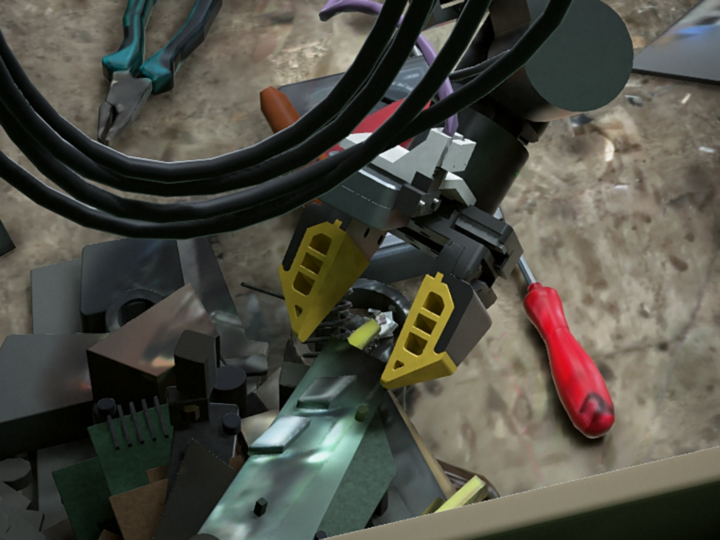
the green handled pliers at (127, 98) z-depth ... 1.49 metres
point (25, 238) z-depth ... 1.45 metres
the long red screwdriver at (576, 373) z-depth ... 1.36 metres
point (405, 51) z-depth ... 0.62 metres
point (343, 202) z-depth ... 1.09 metres
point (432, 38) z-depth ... 1.55 metres
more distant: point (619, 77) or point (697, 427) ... point (697, 427)
